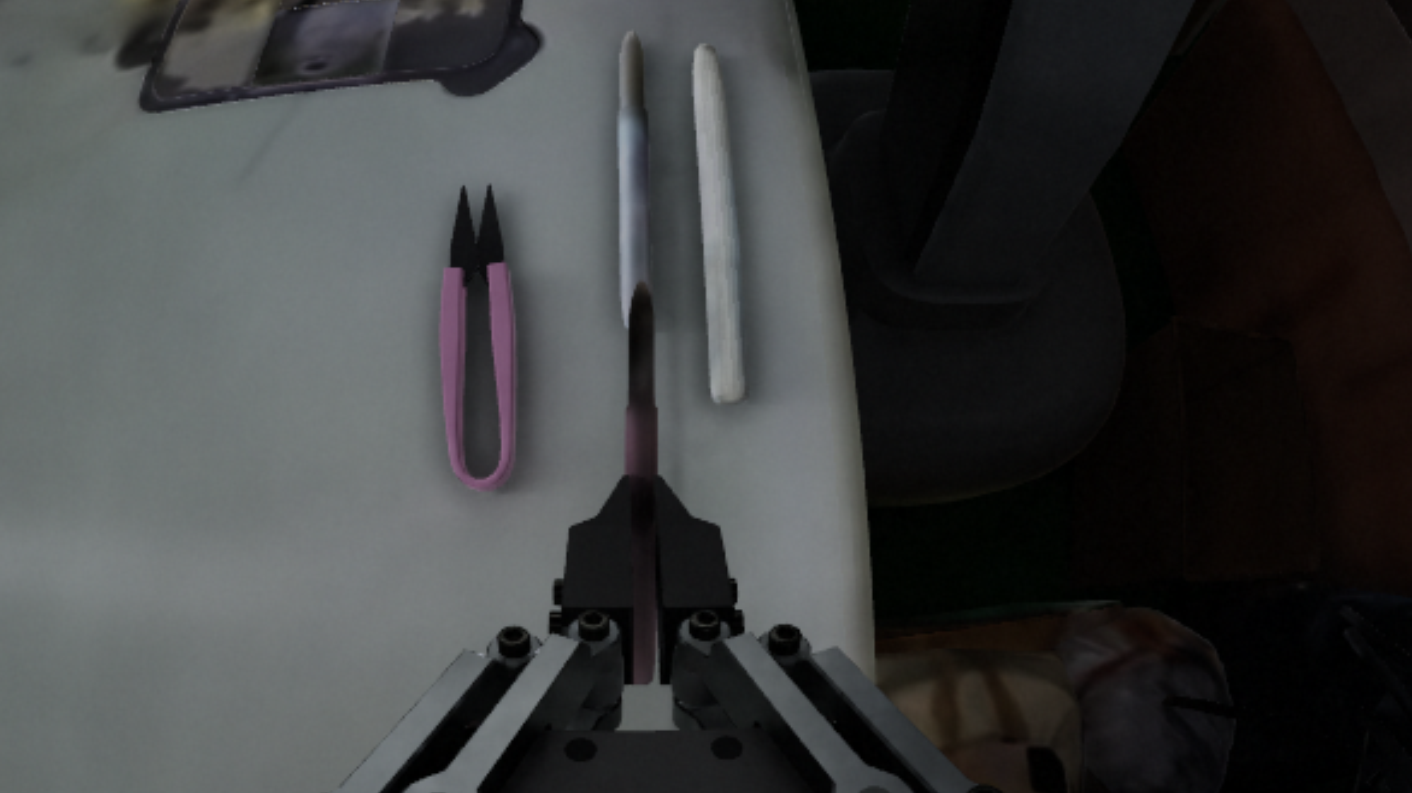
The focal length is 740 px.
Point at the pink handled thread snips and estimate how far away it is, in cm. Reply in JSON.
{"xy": [463, 263], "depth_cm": 24.2}
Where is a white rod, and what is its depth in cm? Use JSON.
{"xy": [726, 275], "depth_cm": 23.4}
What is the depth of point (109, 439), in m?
0.224
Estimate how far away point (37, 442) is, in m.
0.222
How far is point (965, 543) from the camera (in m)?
0.910
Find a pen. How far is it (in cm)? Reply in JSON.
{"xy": [639, 167], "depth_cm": 25.2}
